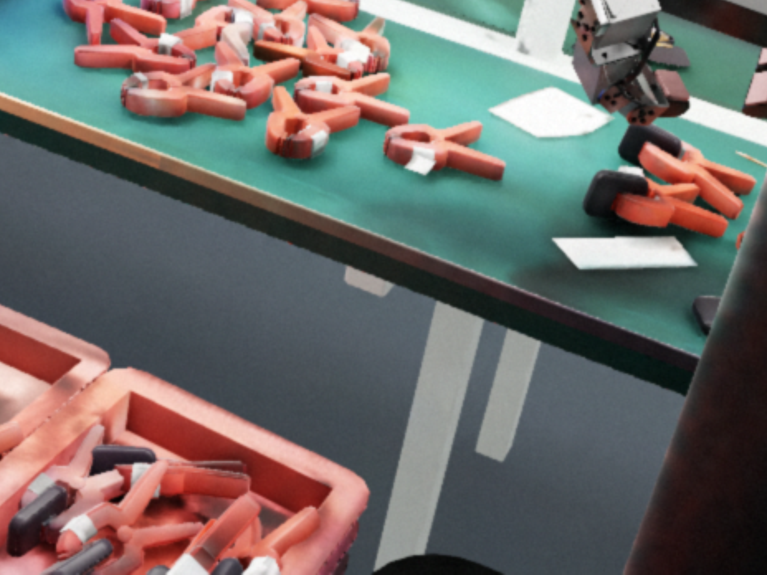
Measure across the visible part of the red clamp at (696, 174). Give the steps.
Actual size ≈ 7.1 cm
Endpoints: (643, 147), (735, 195)
Size in pixels = sqrt((735 - 643)^2 + (195 - 147)^2) = 104 px
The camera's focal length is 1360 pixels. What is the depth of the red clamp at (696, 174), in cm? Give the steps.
Distance = focal length * actual size / size in pixels = 1360 * 7.1 / 104 = 92.8 cm
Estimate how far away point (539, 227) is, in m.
0.884
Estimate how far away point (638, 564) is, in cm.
66.3
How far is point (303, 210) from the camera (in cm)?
85.0
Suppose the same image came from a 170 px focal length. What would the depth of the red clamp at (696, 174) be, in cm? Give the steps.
Distance = focal length * actual size / size in pixels = 170 * 7.1 / 104 = 11.6 cm
